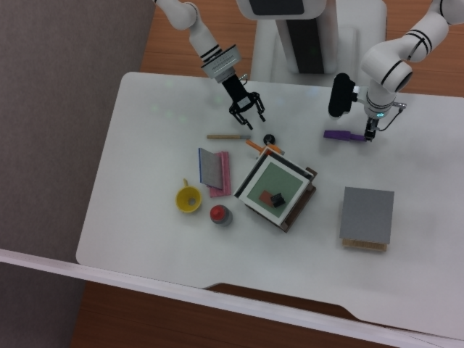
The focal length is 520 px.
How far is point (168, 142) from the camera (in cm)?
150.1
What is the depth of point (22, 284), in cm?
183.4
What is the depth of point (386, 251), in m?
1.277
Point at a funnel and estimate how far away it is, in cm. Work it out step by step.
Pixel: (180, 204)
Edges: (183, 211), (193, 187)
Apparent span = √((193 - 183)² + (211 - 187)²) = 26 px
Physical span ≈ 7.2 cm
Depth = focal length · physical span / apparent span = 520 · 7.2 / 26 = 144.0 cm
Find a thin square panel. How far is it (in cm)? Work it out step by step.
Pixel: (207, 167)
Edges: (210, 152), (211, 187)
Apparent span = √((211 - 210)² + (187 - 152)²) = 35 px
Physical span ≈ 9.5 cm
Depth = focal length · physical span / apparent span = 520 · 9.5 / 35 = 141.1 cm
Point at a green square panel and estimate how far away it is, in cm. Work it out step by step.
Pixel: (289, 183)
Edges: (262, 208), (286, 171)
Apparent span = √((286 - 262)² + (208 - 171)²) = 44 px
Physical span ≈ 10.4 cm
Depth = focal length · physical span / apparent span = 520 · 10.4 / 44 = 122.9 cm
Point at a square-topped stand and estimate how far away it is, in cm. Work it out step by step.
Pixel: (371, 231)
Edges: (341, 216), (391, 221)
Apparent span = √((391 - 341)² + (221 - 216)²) = 50 px
Physical span ≈ 11.0 cm
Depth = focal length · physical span / apparent span = 520 · 11.0 / 50 = 114.4 cm
